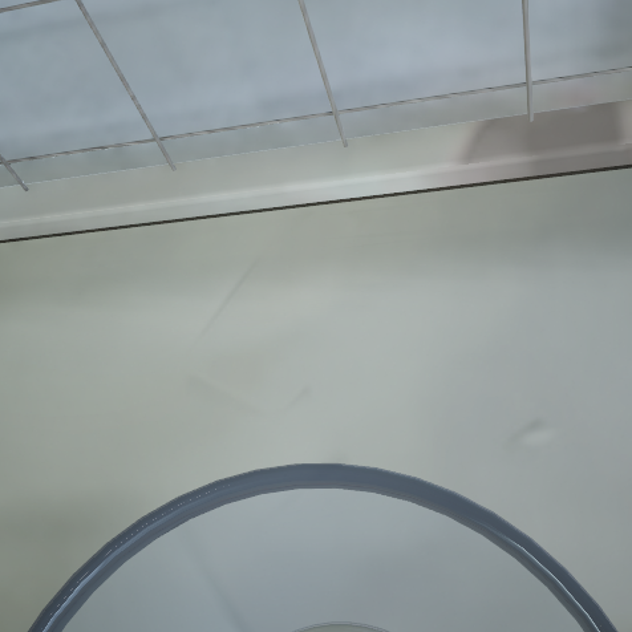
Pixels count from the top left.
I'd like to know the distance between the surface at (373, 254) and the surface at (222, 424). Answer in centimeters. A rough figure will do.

The distance of the surface at (373, 254) from the surface at (222, 424) is about 8 cm.

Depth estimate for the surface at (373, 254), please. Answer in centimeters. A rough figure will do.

The surface at (373, 254) has a depth from the camera of 27 cm.

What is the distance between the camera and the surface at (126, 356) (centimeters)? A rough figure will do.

The depth of the surface at (126, 356) is 27 cm.

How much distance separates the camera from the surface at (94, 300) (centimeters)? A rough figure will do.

From the lens, the surface at (94, 300) is about 29 cm away.

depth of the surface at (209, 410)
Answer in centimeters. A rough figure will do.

The z-distance from the camera to the surface at (209, 410) is 25 cm.

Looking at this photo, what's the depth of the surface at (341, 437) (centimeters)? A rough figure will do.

The estimated depth of the surface at (341, 437) from the camera is 23 cm.

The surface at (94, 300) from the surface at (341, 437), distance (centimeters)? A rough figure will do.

As the crow flies, the surface at (94, 300) to the surface at (341, 437) is 12 cm.

